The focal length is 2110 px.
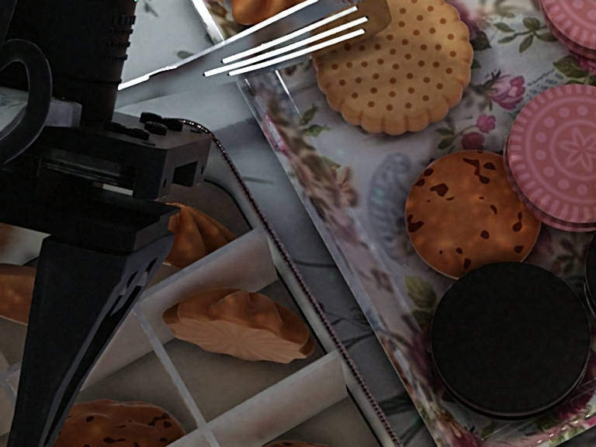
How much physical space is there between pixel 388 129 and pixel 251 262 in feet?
0.23

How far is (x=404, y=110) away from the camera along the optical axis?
0.68 m

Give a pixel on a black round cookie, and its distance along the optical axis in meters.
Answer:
[495, 354], 0.647 meters

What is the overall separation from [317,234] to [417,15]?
79 millimetres

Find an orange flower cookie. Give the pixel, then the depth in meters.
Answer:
[262, 329], 0.627 meters

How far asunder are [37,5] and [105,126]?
0.03 meters

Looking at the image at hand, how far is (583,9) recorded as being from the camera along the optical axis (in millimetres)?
682

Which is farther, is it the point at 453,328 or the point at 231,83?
the point at 231,83

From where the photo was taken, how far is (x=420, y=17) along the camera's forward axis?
68.9 cm

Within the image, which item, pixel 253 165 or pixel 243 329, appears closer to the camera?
pixel 243 329

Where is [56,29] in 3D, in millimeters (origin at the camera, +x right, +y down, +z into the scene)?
(-60, -49, 528)

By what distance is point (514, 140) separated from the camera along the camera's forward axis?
663 millimetres

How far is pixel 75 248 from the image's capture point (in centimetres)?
52.1

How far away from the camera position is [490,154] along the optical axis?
67.4 cm

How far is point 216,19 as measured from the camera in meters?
0.70

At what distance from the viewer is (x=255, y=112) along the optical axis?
26.91 inches

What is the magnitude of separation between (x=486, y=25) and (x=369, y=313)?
0.11m

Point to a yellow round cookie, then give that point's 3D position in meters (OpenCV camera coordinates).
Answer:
(357, 77), at (0.019, -0.047, 0.683)

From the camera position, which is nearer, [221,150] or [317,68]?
[221,150]

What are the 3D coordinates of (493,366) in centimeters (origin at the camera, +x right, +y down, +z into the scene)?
(6.0, 4.4, 64.6)

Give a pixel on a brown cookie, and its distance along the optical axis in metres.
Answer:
(479, 226), 0.661 metres
